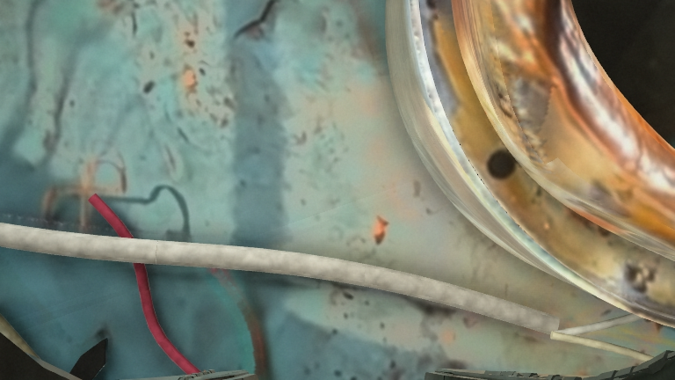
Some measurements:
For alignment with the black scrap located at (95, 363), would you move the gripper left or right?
left

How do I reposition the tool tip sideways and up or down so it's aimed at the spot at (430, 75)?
15 millimeters right, then 23 millimeters up

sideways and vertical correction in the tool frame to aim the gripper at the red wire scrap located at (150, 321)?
41 millimeters left, then 40 millimeters down

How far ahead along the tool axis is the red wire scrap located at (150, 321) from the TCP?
57 millimeters

